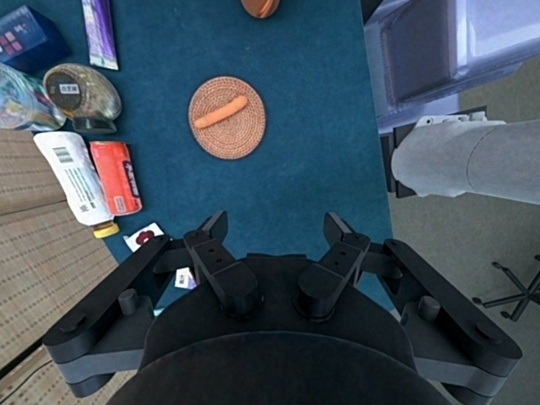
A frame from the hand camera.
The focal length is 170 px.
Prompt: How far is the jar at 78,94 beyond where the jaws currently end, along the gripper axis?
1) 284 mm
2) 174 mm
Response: 2) 174 mm

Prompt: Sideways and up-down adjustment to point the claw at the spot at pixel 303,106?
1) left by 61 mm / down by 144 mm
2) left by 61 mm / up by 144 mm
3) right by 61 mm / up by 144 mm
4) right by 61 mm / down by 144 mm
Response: 3) right by 61 mm / up by 144 mm

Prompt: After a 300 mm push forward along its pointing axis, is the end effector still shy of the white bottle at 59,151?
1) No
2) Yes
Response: 1) No

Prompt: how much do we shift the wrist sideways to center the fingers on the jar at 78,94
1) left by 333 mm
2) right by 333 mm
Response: 1) left by 333 mm

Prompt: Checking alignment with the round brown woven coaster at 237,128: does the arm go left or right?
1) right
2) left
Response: 2) left

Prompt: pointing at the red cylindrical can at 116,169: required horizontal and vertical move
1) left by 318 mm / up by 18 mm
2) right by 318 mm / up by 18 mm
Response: 1) left by 318 mm / up by 18 mm

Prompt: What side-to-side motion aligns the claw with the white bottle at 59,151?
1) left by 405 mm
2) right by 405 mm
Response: 1) left by 405 mm

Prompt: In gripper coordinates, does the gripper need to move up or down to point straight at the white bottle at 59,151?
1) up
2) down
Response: 1) up

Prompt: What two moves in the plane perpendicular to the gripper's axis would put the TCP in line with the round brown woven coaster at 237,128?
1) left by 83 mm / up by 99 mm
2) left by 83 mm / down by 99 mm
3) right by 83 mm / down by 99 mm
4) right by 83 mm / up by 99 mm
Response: 1) left by 83 mm / up by 99 mm

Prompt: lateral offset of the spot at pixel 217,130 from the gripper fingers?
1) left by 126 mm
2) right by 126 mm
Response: 1) left by 126 mm

